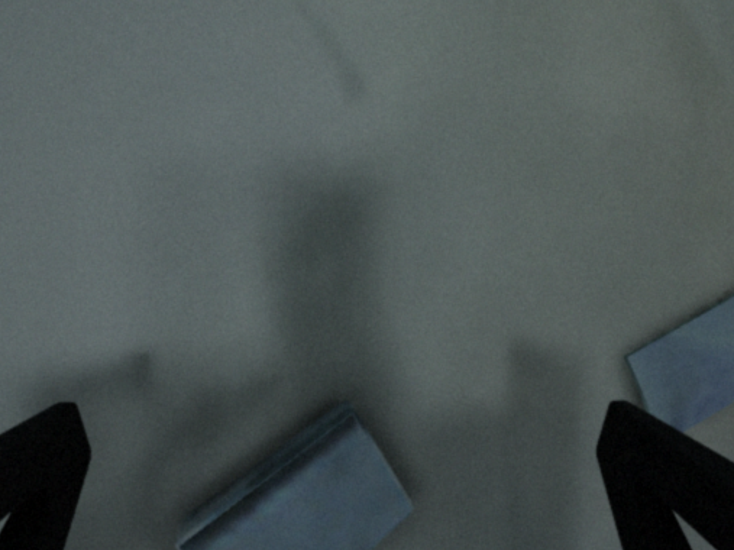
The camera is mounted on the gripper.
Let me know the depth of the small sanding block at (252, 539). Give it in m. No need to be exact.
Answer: 0.15
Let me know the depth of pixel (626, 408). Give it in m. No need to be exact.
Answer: 0.10
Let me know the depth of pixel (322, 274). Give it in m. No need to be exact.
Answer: 0.16
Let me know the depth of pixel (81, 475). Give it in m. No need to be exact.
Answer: 0.11
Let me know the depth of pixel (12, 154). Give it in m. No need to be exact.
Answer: 0.14
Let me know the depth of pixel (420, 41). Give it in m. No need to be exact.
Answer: 0.16
